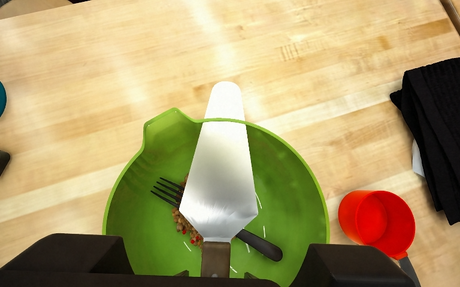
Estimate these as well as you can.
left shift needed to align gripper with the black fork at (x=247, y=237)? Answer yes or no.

no

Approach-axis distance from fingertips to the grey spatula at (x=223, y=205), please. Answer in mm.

Looking down the gripper's axis, the fingertips are behind the grey spatula at (x=223, y=205) by 16 mm.

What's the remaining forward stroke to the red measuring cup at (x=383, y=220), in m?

Only counting the approach direction, the red measuring cup at (x=383, y=220) is forward of the fingertip plane by 0.100 m.

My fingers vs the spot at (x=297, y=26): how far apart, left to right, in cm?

The off-center distance of the spot at (x=297, y=26) from the gripper centerline is 12.3 cm right.

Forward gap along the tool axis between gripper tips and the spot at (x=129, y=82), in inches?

The forward distance from the fingertips along the gripper's pointing direction to the spot at (x=129, y=82) is 6.5 in.

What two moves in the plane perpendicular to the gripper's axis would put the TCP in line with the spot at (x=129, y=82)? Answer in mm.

In the end effector's frame, pointing the fingers straight at the spot at (x=129, y=82) calls for a shift of 133 mm left and 157 mm up.

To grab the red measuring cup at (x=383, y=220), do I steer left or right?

The red measuring cup at (x=383, y=220) lies to the gripper's right.

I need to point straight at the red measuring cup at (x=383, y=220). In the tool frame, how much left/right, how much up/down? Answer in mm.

The in-plane displacement from the gripper axis to the red measuring cup at (x=383, y=220) amounts to 220 mm right and 29 mm down.

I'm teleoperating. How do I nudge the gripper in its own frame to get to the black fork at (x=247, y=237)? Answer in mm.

The fingertips will meet the black fork at (x=247, y=237) after a gripper-frame move of 30 mm right, 15 mm down and 57 mm forward.

